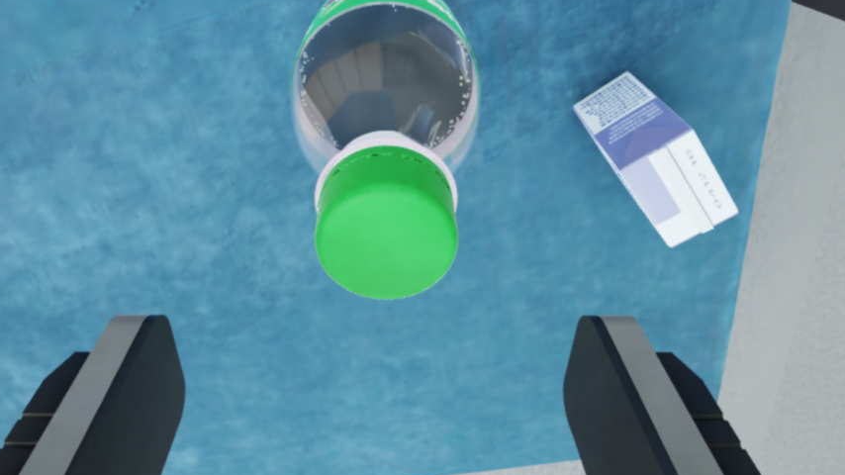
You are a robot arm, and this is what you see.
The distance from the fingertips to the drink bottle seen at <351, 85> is 7.7 centimeters.
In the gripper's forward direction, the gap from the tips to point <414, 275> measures 2.8 centimeters.
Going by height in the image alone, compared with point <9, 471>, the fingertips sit higher.
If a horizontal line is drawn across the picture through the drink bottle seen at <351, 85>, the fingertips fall below it.
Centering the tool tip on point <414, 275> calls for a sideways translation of 0.8 centimeters to the right.
